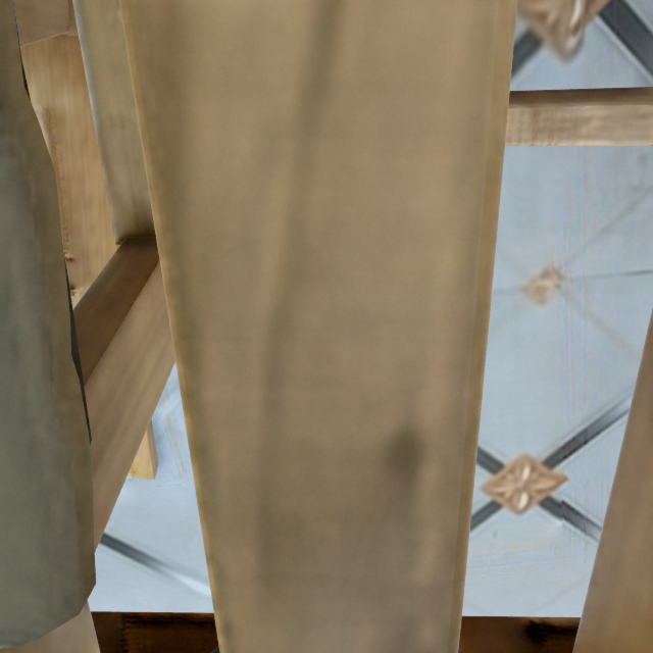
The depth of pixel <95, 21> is 12.2 inches.
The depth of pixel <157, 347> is 12.9 inches.
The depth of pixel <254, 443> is 2.4 inches.
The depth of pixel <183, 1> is 1.7 inches.
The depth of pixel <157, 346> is 12.9 inches.
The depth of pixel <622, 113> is 12.8 inches.
